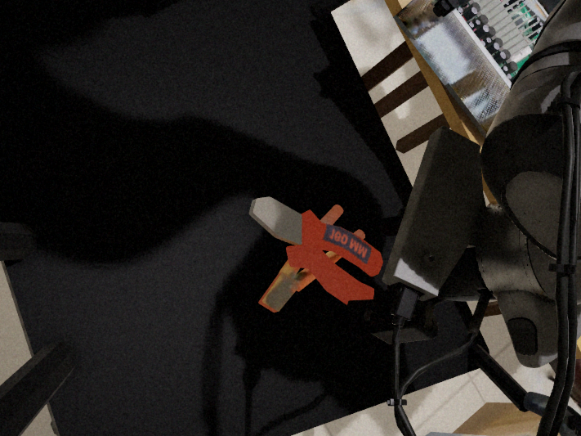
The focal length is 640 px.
1. Depth estimate for the orange handled pliers at pixel (306, 224), please. Use mm.
approx. 644 mm
2. The cutters at pixel (279, 299) is how far from the camera, in mm?
approx. 623 mm
3. What's farther from the viewpoint: the spot at (553, 12) or the spot at (271, 243)?
the spot at (271, 243)
4. Of the spot at (96, 62) and the spot at (346, 174), is the latter farther from the camera? Answer yes or no.
yes
5. What's the depth to the spot at (242, 297), in mm?
approx. 619 mm
6. At what distance from the camera does the spot at (8, 397) appear, in mm?
approx. 391 mm
7. Is the spot at (113, 249) in excess of 300 mm from the lens? Answer yes or no.
yes
